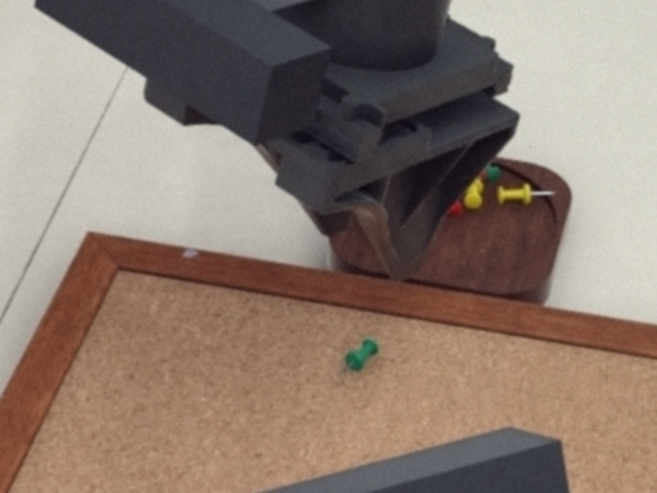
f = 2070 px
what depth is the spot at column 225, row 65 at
About 56.9 centimeters from the camera.
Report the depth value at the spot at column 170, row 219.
I'd say 84.5 centimeters.
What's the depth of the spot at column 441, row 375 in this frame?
Maybe 75.3 centimeters.
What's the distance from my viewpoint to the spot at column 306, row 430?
It's 72.8 centimeters away.
